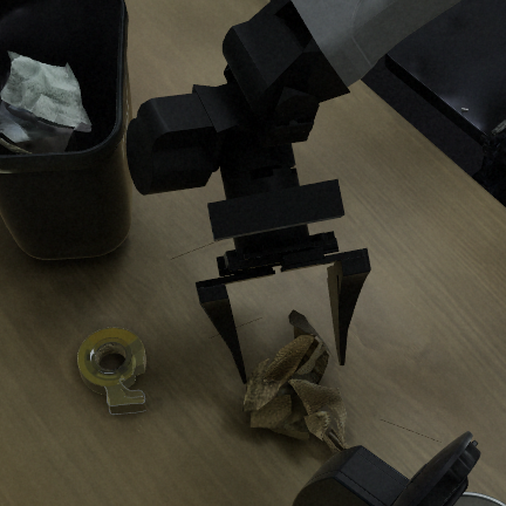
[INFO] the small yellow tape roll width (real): 54 millimeters
